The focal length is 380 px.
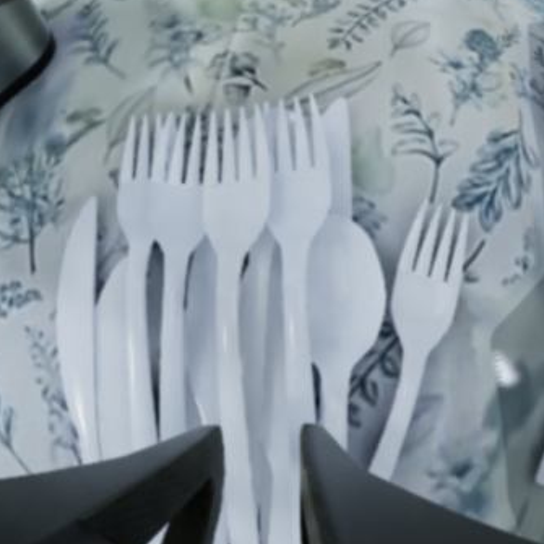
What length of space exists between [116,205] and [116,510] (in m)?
0.12

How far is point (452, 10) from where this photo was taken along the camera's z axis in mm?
156

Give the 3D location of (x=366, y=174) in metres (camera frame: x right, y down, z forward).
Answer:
(0.034, -0.036, 0.135)

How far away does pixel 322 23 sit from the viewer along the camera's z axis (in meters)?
0.15

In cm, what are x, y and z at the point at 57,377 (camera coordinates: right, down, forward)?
(-7.8, 3.9, 12.2)

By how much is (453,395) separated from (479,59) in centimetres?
15.5

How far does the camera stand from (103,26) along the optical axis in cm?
15.9

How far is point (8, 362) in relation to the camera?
123 millimetres

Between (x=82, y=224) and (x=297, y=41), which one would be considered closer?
(x=82, y=224)

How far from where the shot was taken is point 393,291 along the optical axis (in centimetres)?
12.0

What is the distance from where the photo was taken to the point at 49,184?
5.47 inches

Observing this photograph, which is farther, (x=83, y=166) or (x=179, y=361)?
(x=83, y=166)

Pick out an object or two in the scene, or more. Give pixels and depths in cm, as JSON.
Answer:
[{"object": "white fork", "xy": [184, 216], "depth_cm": 12.7}, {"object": "white knife", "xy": [75, 336], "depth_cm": 12.1}]

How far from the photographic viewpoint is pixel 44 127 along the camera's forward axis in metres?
0.15

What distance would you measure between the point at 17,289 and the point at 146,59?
115 mm

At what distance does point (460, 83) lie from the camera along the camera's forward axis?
14.4cm

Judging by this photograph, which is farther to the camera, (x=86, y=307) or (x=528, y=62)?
(x=528, y=62)

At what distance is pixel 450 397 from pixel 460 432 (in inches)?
0.54
